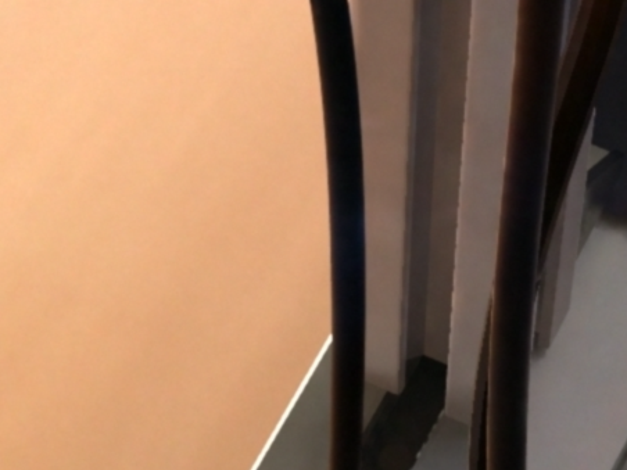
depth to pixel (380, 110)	0.48 m.
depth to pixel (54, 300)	1.43 m.
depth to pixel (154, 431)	1.39 m.
